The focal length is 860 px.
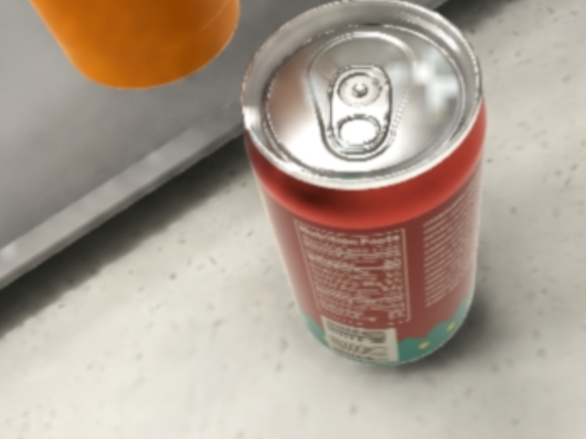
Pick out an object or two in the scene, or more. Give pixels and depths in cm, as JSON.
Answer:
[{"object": "red soda can", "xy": [367, 76], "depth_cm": 19.6}]

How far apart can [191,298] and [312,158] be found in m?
0.116

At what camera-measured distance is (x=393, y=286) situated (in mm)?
214

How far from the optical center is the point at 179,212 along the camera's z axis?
0.309m

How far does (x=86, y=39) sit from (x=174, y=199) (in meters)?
0.089

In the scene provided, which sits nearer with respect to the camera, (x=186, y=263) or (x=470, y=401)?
(x=470, y=401)

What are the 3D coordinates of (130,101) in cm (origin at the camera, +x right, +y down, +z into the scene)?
(-6.4, -4.6, 33.6)

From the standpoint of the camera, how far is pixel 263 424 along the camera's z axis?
0.861 ft

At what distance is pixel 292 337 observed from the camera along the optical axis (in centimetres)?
27.6

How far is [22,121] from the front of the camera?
33.9 centimetres

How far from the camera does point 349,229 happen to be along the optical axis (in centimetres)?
19.1

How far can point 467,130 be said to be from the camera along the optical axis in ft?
0.595

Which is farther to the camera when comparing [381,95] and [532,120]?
[532,120]

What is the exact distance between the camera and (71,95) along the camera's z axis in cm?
34.2

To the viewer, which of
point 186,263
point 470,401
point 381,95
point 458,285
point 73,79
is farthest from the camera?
point 73,79

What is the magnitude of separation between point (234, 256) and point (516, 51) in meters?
0.133

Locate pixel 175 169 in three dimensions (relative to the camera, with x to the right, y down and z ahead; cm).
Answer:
(-4.1, -1.8, 29.7)

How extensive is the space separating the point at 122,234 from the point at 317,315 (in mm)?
96
